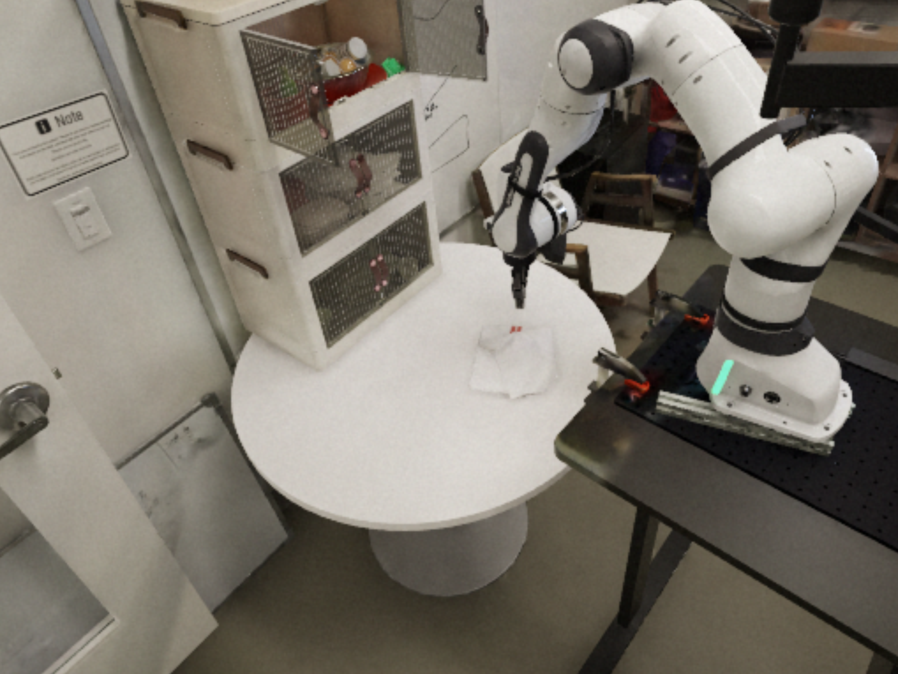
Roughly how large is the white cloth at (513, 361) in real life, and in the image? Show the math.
True size: about 18.7 cm
Edge pixels: (474, 360), (555, 363)
Size in the image = sqrt((555 - 474)^2 + (363 - 360)^2) = 81 px
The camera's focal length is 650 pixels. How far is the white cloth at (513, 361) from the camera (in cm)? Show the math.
Depth = focal length * true size / size in the image = 650 * 18.7 / 81 = 150.1 cm
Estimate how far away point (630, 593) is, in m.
1.579
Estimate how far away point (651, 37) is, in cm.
86.6
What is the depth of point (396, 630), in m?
1.794
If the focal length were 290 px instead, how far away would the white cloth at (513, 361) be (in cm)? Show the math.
Depth = focal length * true size / size in the image = 290 * 18.7 / 81 = 67.0 cm
